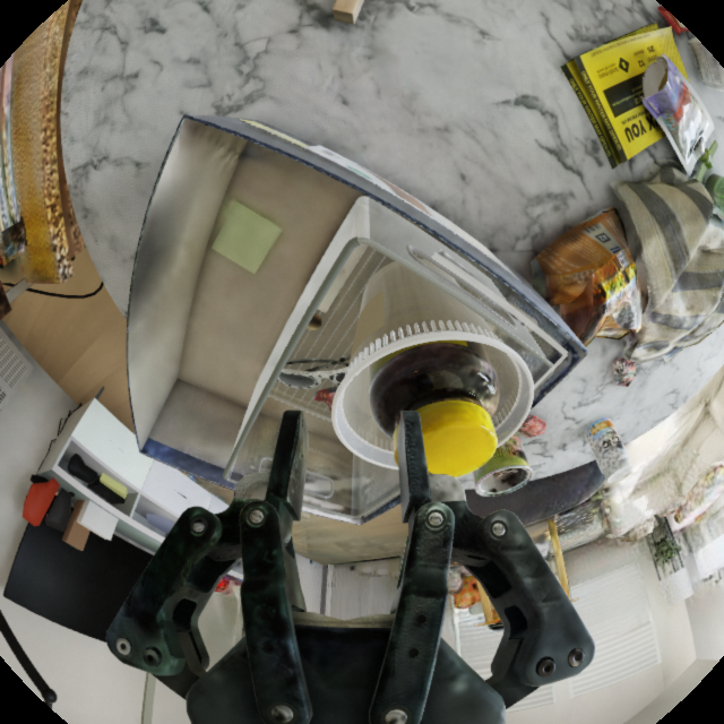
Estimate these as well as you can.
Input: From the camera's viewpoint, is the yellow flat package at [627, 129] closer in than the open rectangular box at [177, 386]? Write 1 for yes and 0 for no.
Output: 1
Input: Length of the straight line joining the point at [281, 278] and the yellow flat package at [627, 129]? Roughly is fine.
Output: 35 centimeters
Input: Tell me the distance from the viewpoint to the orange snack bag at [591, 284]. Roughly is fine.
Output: 20 centimeters
